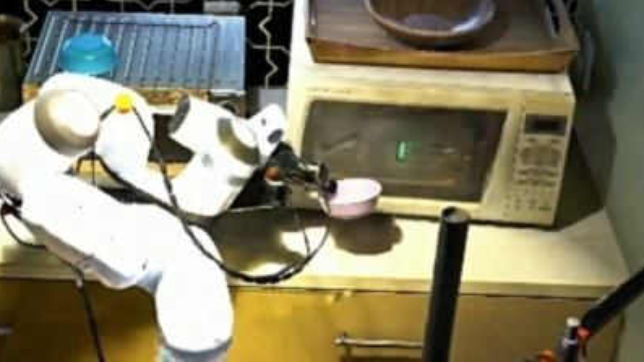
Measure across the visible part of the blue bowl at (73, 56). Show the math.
Real size ≈ 10.6 cm
Edges: (60, 53), (116, 53)
Apparent size = 116 − 60 = 56 px
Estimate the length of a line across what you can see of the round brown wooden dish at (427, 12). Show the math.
Real size ≈ 24.9 cm
Edges: (366, 9), (494, 9)
Apparent size = 494 − 366 = 128 px
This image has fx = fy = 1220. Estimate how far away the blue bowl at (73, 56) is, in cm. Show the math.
Distance from the camera = focal length × real size / apparent size = 1220 × 10.6 / 56 = 230.9 cm
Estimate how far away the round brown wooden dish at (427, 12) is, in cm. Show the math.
Distance from the camera = focal length × real size / apparent size = 1220 × 24.9 / 128 = 237.3 cm
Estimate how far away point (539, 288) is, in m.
2.23
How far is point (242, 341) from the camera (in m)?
2.32
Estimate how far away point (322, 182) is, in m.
2.18
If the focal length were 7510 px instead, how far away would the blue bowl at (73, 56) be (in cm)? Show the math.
Distance from the camera = focal length × real size / apparent size = 7510 × 10.6 / 56 = 1421.5 cm
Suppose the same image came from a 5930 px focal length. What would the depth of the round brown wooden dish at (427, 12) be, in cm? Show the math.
Distance from the camera = focal length × real size / apparent size = 5930 × 24.9 / 128 = 1153.6 cm
